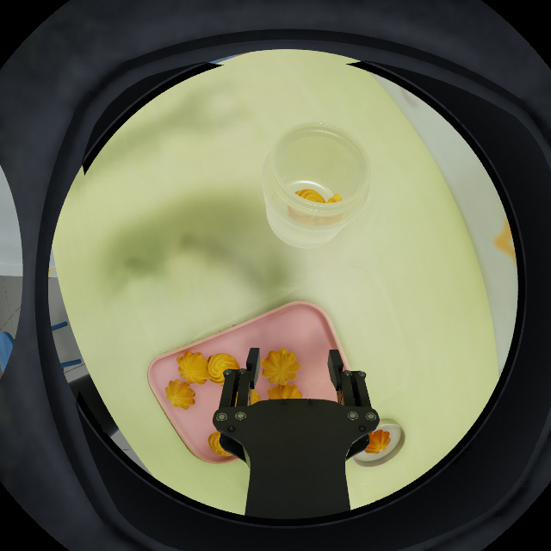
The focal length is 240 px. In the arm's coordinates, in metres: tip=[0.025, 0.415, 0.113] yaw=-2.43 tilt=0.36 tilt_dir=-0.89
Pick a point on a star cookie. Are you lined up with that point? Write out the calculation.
Star cookie: at (281, 365)
Spot straight below the gripper: (290, 336)
Offset right in the picture ≈ -0.009 m
Offset up in the picture ≈ -0.028 m
Picture right, in the arm's axes = (cos(yaw), sin(yaw)) = (cos(-2.43), sin(-2.43)) = (-0.757, -0.653)
Picture up, in the arm's axes = (-sin(yaw), cos(yaw)) = (0.653, -0.757)
Move = offset right × picture right + offset up × picture up = -0.009 × (-0.757, -0.653) + (-0.028) × (0.653, -0.757) = (-0.011, 0.027) m
Goal = tip + move = (0.025, 0.415) + (-0.011, 0.027) = (0.014, 0.442) m
Distance to move = √((-0.011)² + 0.027²) = 0.029 m
Lined up (within 0.02 m)? 0.029 ≥ 0.02, so no
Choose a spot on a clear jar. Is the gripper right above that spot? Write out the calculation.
Clear jar: at (289, 164)
Spot straight below the gripper: (290, 336)
Offset right in the picture ≈ -0.009 m
Offset up in the picture ≈ 0.174 m
Picture right, in the arm's axes = (cos(yaw), sin(yaw)) = (cos(-2.43), sin(-2.43)) = (-0.757, -0.653)
Picture up, in the arm's axes = (-sin(yaw), cos(yaw)) = (0.653, -0.757)
Move = offset right × picture right + offset up × picture up = -0.009 × (-0.757, -0.653) + 0.174 × (0.653, -0.757) = (0.120, -0.126) m
Goal = tip + move = (0.025, 0.415) + (0.120, -0.126) = (0.145, 0.289) m
Distance to move = √(0.120² + (-0.126)²) = 0.174 m
Lined up (within 0.02 m)? 0.174 ≥ 0.02, so no
